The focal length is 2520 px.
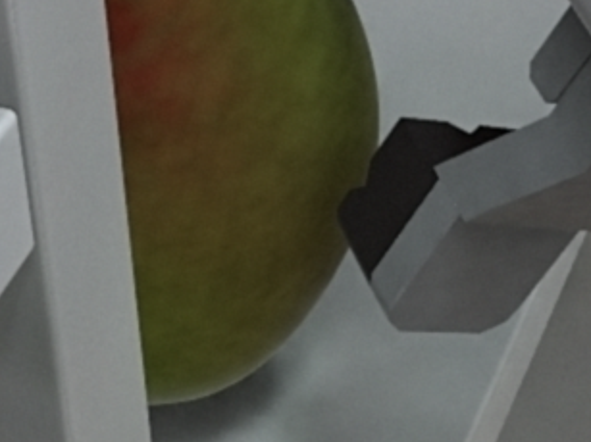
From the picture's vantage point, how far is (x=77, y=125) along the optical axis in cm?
16.9

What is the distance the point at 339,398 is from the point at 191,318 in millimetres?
39

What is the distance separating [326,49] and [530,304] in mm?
57

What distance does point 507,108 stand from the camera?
360 millimetres

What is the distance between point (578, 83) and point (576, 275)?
0.290 metres

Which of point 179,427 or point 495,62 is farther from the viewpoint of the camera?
point 495,62

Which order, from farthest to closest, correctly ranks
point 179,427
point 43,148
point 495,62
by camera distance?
point 495,62 → point 179,427 → point 43,148

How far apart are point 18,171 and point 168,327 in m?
0.120

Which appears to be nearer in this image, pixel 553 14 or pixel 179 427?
pixel 179 427

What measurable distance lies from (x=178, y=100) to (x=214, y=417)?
0.177 ft

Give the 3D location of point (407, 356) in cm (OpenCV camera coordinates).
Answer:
(1.4, 1.7, 31.9)

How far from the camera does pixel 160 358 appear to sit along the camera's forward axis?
285mm

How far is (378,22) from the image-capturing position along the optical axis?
1.241 feet

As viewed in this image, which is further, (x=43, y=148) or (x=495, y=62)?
(x=495, y=62)

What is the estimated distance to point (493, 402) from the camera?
316 mm

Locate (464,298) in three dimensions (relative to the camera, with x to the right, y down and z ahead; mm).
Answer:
(18, 8, 266)

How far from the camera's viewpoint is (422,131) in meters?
0.263

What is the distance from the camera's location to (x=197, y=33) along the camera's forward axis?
0.904ft

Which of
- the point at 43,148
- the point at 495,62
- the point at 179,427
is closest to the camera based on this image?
the point at 43,148

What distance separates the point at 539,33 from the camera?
0.374 meters

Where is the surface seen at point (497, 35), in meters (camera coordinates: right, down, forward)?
(0.030, -0.028, 0.374)

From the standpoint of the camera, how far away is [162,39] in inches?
10.79

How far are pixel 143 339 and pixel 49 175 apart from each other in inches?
4.61
